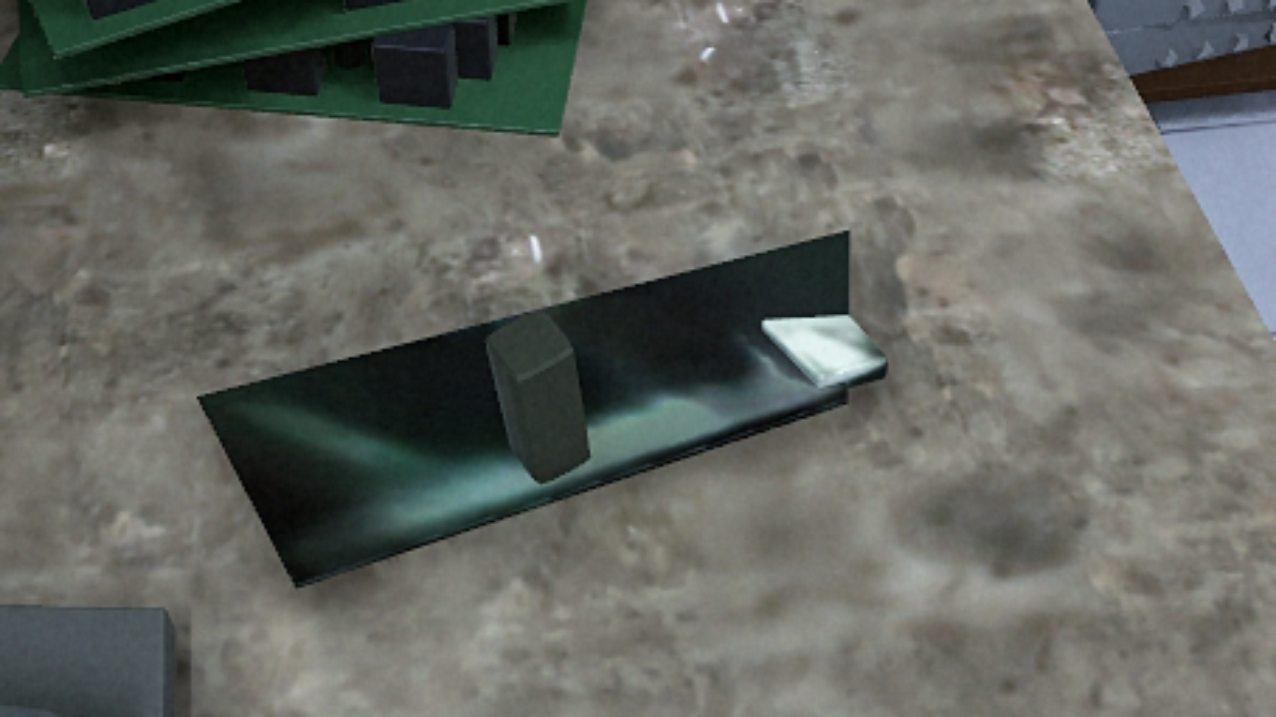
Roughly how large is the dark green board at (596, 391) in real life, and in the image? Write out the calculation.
Physical size ~ 14.2 cm
Edge pixels: (247, 492), (850, 318)
Apparent size = sqrt((850 - 247)**2 + (492 - 318)**2) = 628 px
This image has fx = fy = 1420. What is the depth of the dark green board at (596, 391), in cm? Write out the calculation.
Distance from the camera = focal length * physical size / apparent size = 1420 * 14.2 / 628 = 32.1 cm
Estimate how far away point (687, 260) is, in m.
0.353
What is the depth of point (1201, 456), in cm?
31.5
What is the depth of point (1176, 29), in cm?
146.9
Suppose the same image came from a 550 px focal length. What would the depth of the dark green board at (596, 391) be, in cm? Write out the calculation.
Distance from the camera = focal length * physical size / apparent size = 550 * 14.2 / 628 = 12.4 cm
